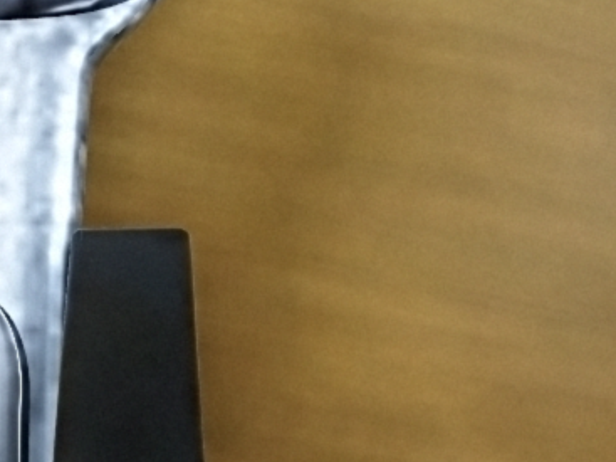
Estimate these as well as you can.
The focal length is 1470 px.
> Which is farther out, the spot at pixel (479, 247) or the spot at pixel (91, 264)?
the spot at pixel (479, 247)
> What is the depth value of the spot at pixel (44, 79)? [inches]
approximately 3.6 in
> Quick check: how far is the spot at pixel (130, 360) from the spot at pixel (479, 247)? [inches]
approximately 2.4 in
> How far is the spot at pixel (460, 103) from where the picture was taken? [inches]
approximately 5.3 in
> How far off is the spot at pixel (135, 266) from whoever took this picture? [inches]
approximately 3.3 in
